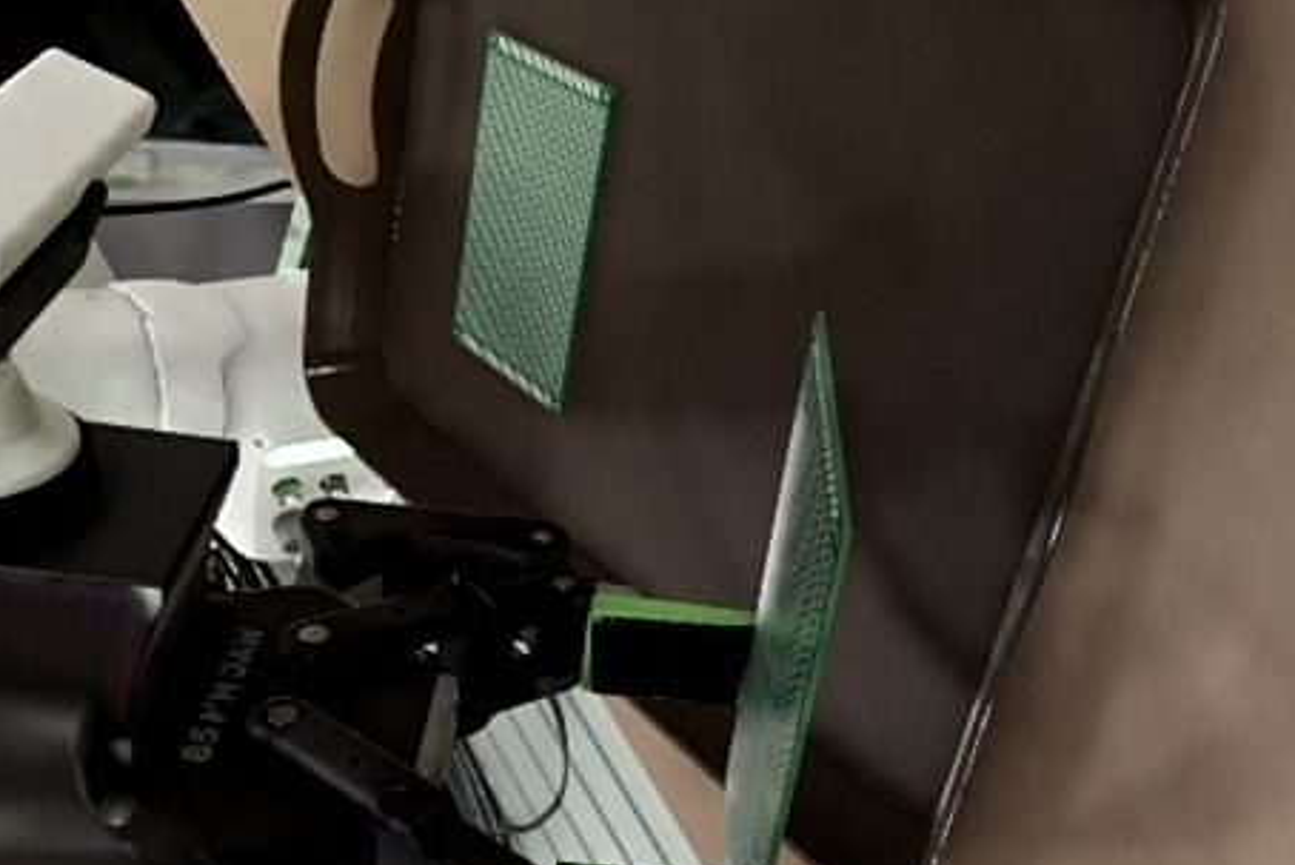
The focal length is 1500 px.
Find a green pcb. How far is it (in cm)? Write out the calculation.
Location: (509, 209)
Endpoints: (512, 382), (552, 60)
Apparent size = sqrt((552 - 512)**2 + (382 - 60)**2) = 324 px
Actual size ~ 11.9 cm
Depth = focal length * actual size / apparent size = 1500 * 11.9 / 324 = 55.1 cm
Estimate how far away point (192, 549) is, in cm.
25.7
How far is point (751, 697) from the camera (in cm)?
32.1
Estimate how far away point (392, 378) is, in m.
0.653
